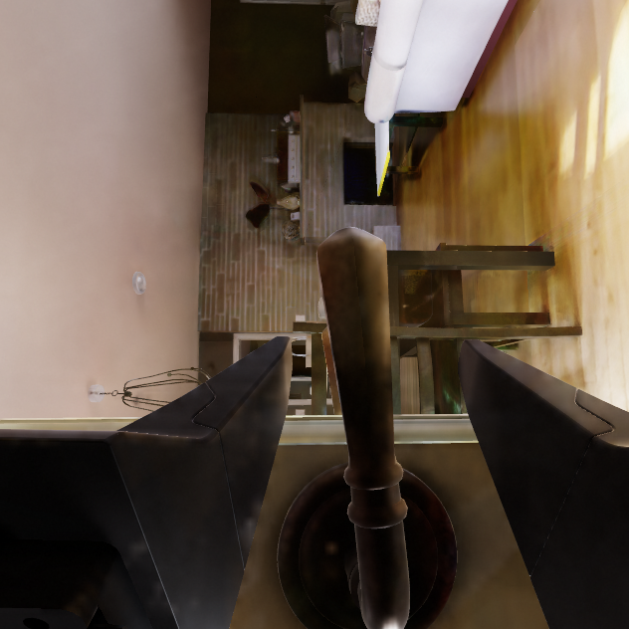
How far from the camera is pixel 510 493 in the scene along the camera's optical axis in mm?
77

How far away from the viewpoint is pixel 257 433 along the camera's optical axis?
0.254 feet

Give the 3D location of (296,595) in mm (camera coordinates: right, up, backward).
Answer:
(-6, -104, -129)

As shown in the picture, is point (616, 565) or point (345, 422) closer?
point (616, 565)

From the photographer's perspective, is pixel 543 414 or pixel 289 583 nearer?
pixel 543 414

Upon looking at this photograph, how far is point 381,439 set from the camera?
9.0cm

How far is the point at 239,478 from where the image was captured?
69mm

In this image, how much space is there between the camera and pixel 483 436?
0.089m

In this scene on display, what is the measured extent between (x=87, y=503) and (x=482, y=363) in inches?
3.22

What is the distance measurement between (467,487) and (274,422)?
0.098 meters

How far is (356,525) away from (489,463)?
3.6cm

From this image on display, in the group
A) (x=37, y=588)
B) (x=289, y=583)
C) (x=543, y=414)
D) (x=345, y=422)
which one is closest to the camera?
(x=37, y=588)

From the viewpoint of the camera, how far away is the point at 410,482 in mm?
136

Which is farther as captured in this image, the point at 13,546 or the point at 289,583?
the point at 289,583

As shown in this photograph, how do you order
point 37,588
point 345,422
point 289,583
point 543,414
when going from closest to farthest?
1. point 37,588
2. point 543,414
3. point 345,422
4. point 289,583

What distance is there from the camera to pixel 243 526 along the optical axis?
72 millimetres

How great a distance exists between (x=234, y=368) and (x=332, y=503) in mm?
81

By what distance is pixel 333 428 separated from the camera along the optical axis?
0.153 metres

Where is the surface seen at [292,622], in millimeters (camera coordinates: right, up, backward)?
(-8, -118, -133)

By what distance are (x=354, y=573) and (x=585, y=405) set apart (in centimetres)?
8.8

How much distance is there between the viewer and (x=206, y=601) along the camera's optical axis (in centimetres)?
5.7

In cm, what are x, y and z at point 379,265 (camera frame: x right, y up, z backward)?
(1.8, 1.1, -9.9)
